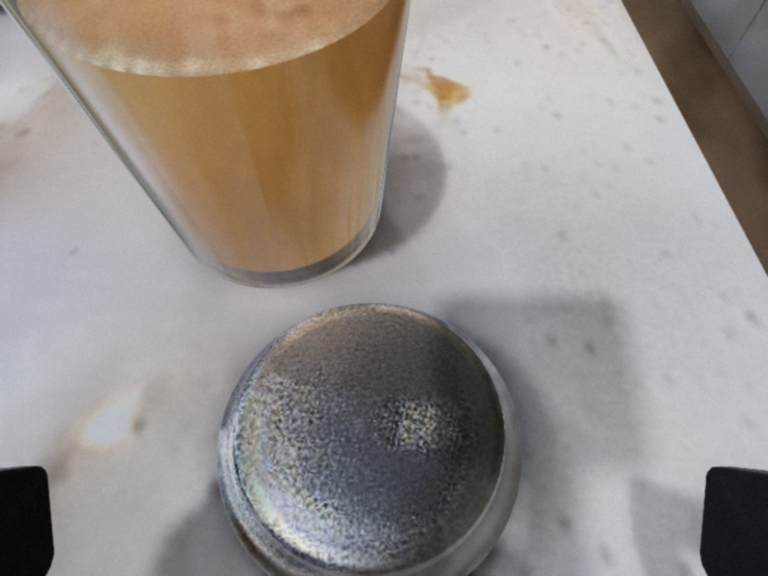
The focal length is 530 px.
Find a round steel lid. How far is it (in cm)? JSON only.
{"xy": [386, 489], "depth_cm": 10.7}
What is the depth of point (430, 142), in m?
0.176
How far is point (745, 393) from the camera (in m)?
0.132
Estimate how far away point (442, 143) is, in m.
0.175
